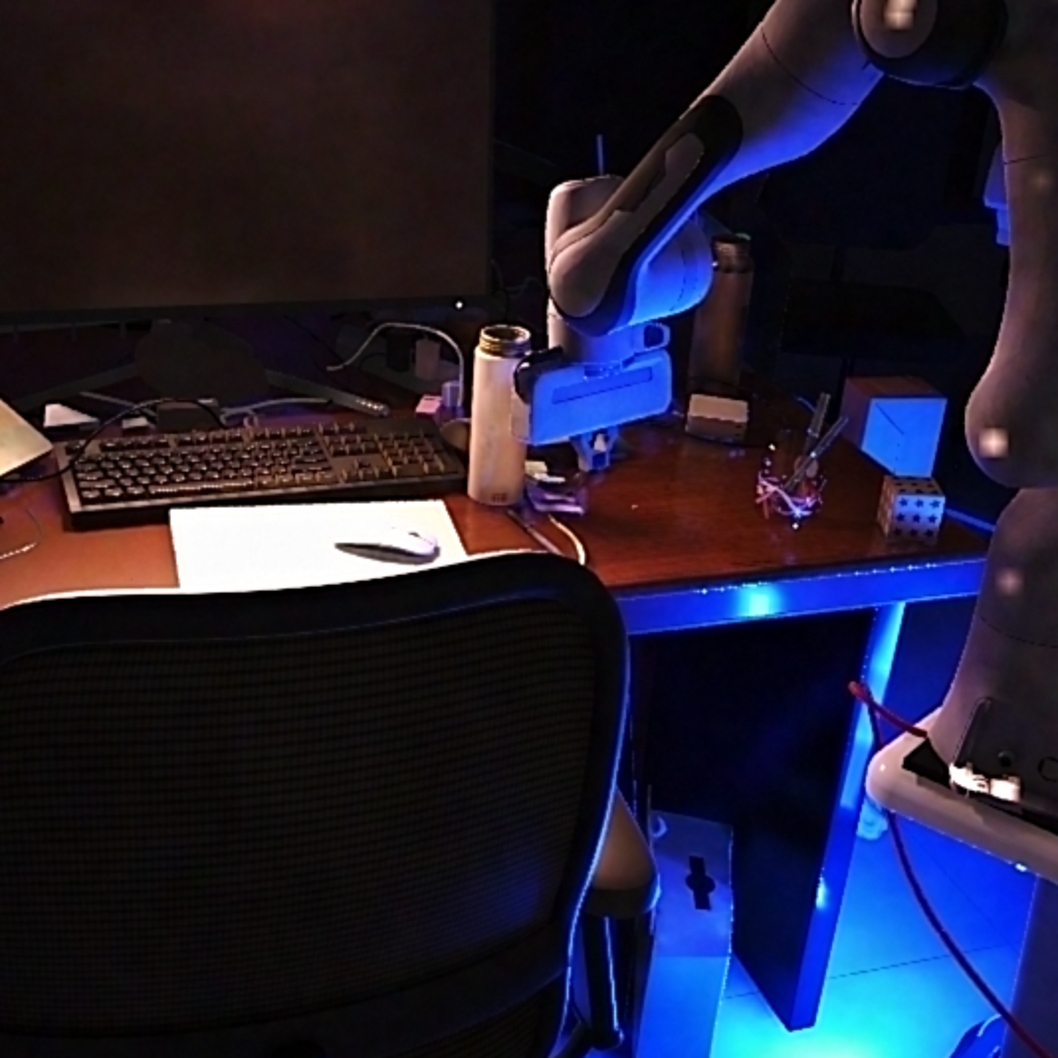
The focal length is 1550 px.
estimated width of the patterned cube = 8 cm
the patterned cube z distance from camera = 177 cm
